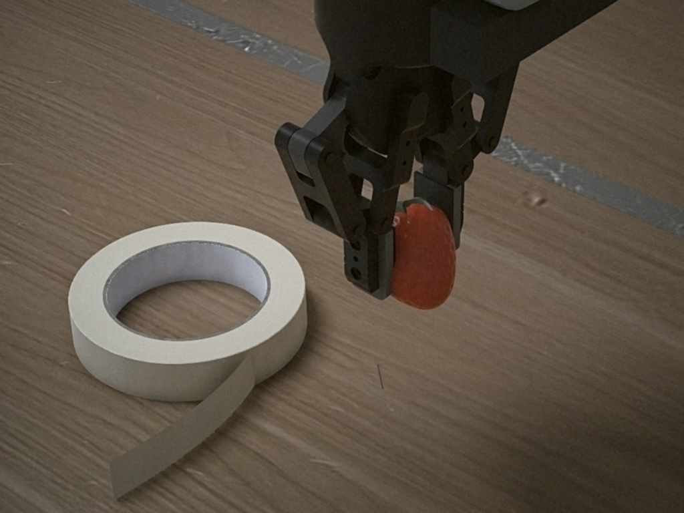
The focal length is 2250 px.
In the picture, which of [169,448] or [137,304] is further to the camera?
[137,304]

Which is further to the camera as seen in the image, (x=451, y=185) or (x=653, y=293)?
(x=653, y=293)

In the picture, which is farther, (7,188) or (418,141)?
(7,188)

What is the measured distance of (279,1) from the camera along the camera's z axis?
1.388m

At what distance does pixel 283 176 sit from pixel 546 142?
0.147 metres

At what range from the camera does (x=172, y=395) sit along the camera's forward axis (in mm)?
1074

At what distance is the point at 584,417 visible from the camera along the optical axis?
1.056 meters

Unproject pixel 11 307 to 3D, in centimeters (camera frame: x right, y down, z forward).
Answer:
(-16.7, 2.6, 114.2)

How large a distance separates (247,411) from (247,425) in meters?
0.011

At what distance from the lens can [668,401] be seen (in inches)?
41.86

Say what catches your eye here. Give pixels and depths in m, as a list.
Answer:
- cream masking tape [117,361]: 1.073 m
- toy strawberry [415,250]: 0.975 m

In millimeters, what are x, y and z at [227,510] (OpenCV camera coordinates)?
(-51, 114, 1013)

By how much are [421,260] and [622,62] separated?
38.1 cm

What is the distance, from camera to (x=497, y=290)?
1.139m

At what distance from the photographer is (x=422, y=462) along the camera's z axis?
1.034 meters

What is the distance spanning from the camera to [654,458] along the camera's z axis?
1.031m

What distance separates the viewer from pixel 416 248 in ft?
3.201

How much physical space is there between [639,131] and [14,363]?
37.9 cm
